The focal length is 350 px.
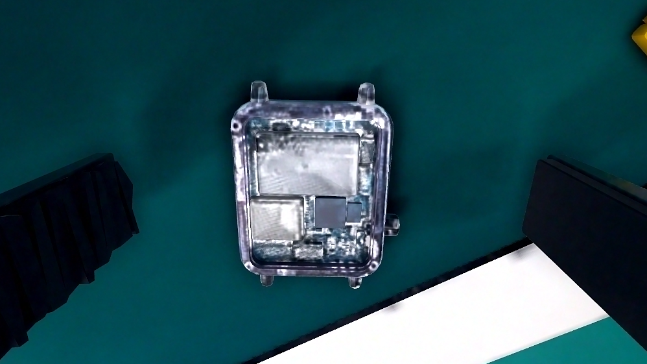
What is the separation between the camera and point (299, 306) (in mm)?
113

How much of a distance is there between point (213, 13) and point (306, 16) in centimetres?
2.2

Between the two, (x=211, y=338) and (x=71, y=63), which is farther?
(x=211, y=338)

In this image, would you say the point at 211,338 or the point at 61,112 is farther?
the point at 211,338

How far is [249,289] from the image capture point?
0.111 metres

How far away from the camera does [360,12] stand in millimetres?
84

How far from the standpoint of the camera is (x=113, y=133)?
0.094 m

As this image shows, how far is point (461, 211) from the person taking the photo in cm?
10.1

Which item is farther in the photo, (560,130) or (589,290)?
(560,130)

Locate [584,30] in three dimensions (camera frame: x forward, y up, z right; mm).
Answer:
(84, 36, 62)

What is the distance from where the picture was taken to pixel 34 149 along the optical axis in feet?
0.314

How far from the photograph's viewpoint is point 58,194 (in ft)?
0.207

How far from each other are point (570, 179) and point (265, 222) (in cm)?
6.9

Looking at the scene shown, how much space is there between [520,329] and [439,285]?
32mm

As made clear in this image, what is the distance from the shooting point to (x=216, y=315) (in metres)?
0.115

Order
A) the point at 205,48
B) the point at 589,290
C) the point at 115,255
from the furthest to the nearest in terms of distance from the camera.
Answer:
the point at 115,255
the point at 205,48
the point at 589,290

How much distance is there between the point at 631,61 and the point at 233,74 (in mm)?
98

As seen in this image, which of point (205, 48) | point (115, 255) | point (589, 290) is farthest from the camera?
point (115, 255)

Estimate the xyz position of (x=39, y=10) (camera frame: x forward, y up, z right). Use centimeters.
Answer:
(8.4, 4.1, -6.8)

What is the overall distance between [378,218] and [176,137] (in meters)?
0.058

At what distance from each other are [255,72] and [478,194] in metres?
0.069

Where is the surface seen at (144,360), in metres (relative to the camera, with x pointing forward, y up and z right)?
(0.122, -0.062, -0.062)

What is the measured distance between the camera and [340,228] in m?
0.096
